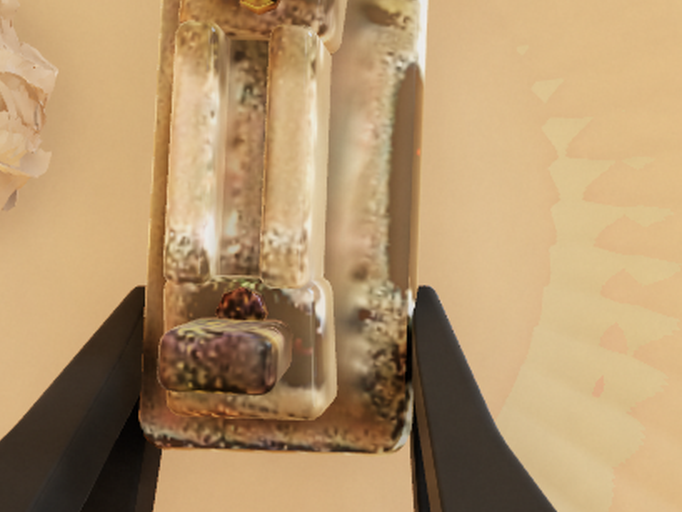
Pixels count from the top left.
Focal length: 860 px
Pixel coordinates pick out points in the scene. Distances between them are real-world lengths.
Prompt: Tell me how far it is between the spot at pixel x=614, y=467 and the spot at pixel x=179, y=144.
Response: about 8.9cm

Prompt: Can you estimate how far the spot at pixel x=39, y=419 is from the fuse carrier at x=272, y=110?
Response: about 4.3cm

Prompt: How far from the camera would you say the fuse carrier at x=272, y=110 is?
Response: about 10.1cm

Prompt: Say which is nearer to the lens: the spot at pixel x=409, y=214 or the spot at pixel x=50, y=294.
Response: the spot at pixel x=409, y=214

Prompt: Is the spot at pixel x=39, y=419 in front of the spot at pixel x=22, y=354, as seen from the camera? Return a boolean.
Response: true

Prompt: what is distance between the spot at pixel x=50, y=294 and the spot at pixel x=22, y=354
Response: about 1.2cm

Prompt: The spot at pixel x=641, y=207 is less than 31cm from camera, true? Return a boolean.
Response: true

